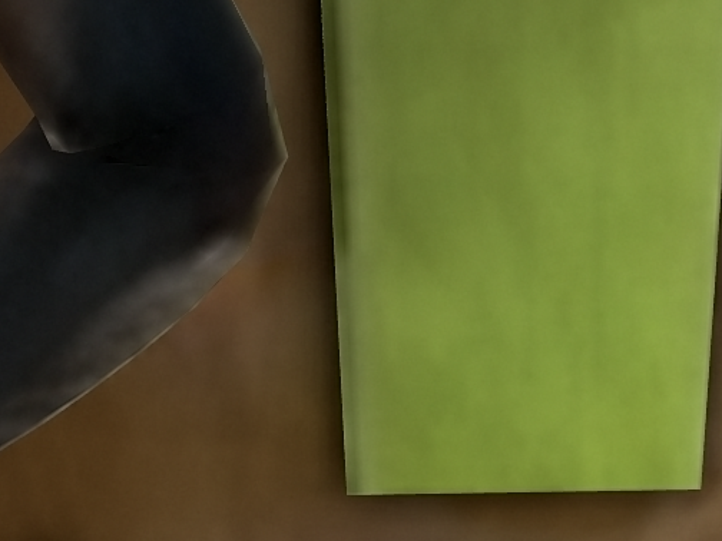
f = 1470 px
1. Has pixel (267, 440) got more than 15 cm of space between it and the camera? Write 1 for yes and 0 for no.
0
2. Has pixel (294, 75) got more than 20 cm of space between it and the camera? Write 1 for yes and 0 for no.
0
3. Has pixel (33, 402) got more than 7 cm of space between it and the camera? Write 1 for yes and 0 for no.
1
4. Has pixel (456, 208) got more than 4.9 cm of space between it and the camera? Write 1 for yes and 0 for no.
1
